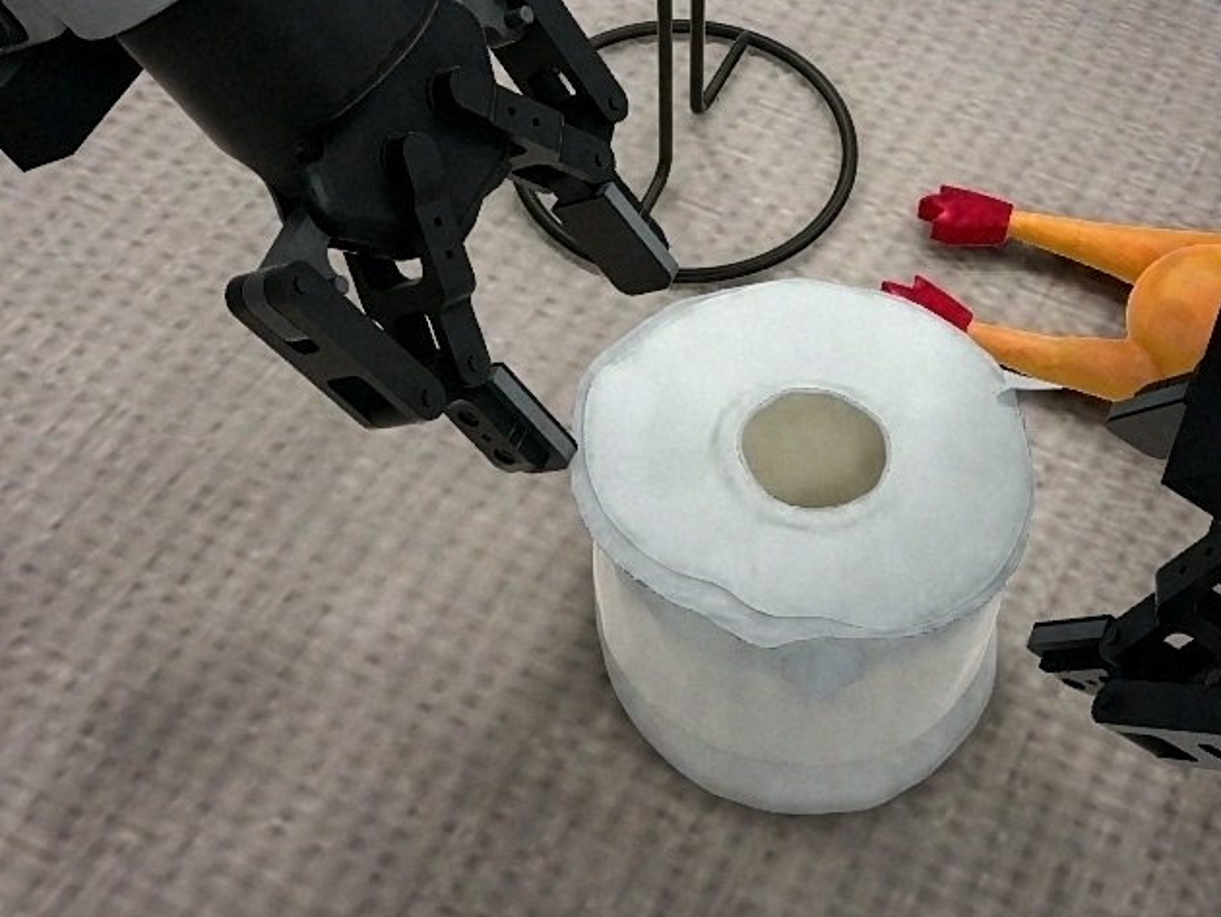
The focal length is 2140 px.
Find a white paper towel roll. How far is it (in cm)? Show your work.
Position in the image: (745, 421)
Edge pixels: (728, 798), (841, 285)
Span in the image = √((841 − 728)² + (798 − 285)²) = 525 px
Physical span ≈ 15.5 cm
Depth = focal length × physical span / span in the image = 2140 × 15.5 / 525 = 63.2 cm
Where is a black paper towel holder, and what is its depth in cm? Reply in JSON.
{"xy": [605, 37], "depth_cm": 81.9}
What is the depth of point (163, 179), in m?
0.775
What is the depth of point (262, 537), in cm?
68.8
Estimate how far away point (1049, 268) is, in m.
0.767
